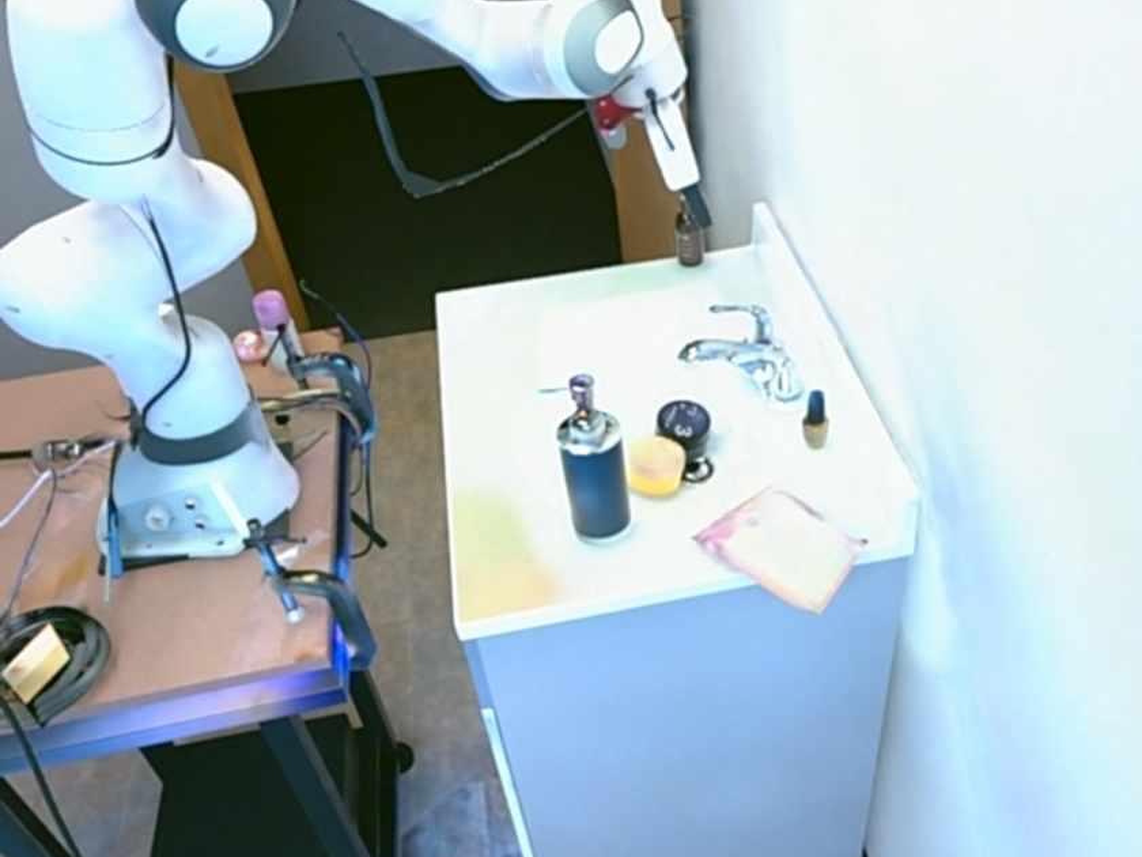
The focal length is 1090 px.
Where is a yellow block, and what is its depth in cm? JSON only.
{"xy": [52, 649], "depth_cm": 105.3}
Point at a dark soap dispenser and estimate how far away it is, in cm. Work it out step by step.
Position in the image: (592, 486)
Endpoints: (564, 483), (626, 475)
Span in pixels = √((626 − 564)² + (483 − 475)²) = 63 px
Real span ≈ 6.3 cm
Distance from the camera = focal length × real span ÷ span in pixels = 1090 × 6.3 ÷ 63 = 109.0 cm
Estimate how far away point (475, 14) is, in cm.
111.0
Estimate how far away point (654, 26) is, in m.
1.164
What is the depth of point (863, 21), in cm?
101.0
